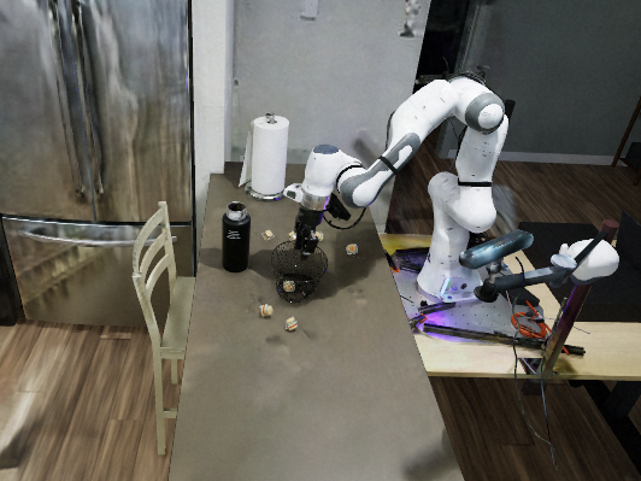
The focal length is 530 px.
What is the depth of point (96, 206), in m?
2.260
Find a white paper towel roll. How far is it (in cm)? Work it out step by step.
Location: (264, 159)
Endpoints: (245, 150), (286, 157)
Span in the image = √((286 - 245)² + (157 - 150)²) = 42 px
Physical span ≈ 16.8 cm
Distance = focal length · physical span / span in the image = 530 · 16.8 / 42 = 212.0 cm
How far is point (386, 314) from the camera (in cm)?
158.9
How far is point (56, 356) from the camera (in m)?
2.514
